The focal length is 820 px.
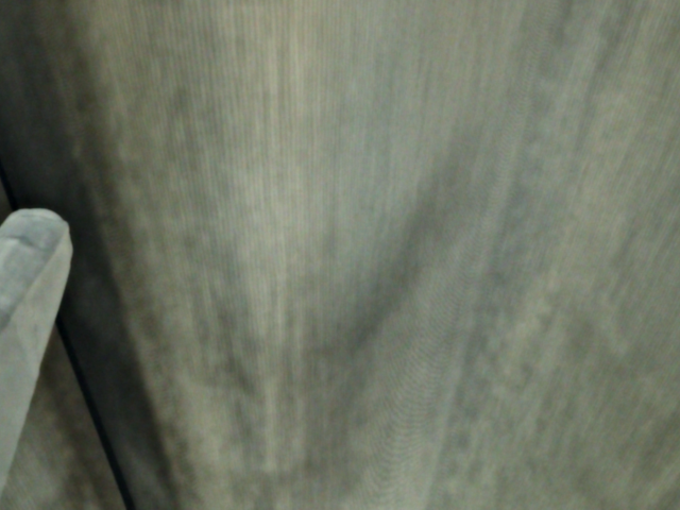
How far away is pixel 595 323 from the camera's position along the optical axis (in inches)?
13.78

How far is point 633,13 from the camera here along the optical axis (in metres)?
0.260

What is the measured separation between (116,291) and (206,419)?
0.052m

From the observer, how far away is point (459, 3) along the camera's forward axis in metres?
0.195

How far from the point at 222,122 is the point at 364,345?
0.364ft

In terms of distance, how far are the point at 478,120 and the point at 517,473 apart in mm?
273

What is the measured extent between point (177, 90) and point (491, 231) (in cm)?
18.9

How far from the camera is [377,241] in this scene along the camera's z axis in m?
0.218

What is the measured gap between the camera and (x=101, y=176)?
0.664 ft

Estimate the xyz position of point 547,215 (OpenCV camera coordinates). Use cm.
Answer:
(8.4, -1.6, 33.1)

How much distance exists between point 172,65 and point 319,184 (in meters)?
0.044

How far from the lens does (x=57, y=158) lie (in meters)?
0.253

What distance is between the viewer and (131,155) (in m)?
0.175

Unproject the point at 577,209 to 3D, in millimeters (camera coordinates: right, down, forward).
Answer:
(93, -18, 322)

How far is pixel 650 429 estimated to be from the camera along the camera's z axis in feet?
1.159

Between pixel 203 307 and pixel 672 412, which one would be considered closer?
pixel 203 307

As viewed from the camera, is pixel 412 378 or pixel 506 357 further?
pixel 506 357

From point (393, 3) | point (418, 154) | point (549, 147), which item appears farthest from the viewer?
point (549, 147)

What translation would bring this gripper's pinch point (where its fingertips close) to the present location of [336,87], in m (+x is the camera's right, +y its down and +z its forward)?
(-0.011, -0.029, 0.041)

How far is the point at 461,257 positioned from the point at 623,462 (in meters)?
0.150

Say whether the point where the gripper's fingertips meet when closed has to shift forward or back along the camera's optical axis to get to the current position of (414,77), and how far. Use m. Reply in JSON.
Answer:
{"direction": "forward", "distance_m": 0.069}

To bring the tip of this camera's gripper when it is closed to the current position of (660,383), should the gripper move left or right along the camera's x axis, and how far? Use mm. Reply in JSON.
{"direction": "right", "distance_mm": 121}

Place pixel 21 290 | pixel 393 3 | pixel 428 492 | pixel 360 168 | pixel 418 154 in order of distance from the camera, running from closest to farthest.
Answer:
1. pixel 21 290
2. pixel 393 3
3. pixel 360 168
4. pixel 418 154
5. pixel 428 492

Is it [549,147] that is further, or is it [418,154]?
[549,147]

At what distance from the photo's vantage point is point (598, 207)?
0.315 meters

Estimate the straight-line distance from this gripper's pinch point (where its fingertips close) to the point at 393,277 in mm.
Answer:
122

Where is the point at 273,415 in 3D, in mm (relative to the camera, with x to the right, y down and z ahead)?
(-19, 45, 230)
